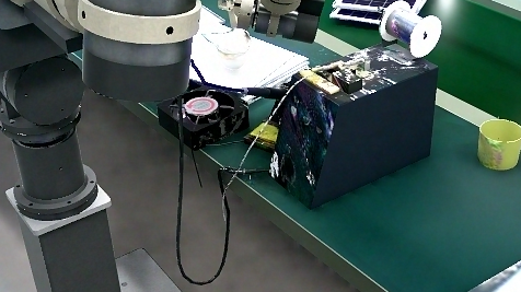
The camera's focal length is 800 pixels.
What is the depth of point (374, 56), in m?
1.267
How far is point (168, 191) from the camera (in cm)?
252.0
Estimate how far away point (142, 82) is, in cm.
76.9
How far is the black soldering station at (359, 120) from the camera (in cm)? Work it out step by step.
Actual size ≈ 29.7 cm
Edge pixels: (284, 188), (426, 60)
Size in pixels = √((426 − 284)² + (188 − 60)²) = 191 px
Depth = focal length × actual size ÷ size in pixels = 800 × 29.7 ÷ 191 = 124.4 cm
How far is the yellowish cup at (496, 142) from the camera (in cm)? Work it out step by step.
Actual size ≈ 6.6 cm
Edge pixels: (479, 139), (520, 148)
Size in pixels = √((520 − 479)² + (148 − 139)²) = 42 px
Depth = focal length × actual size ÷ size in pixels = 800 × 6.6 ÷ 42 = 125.7 cm
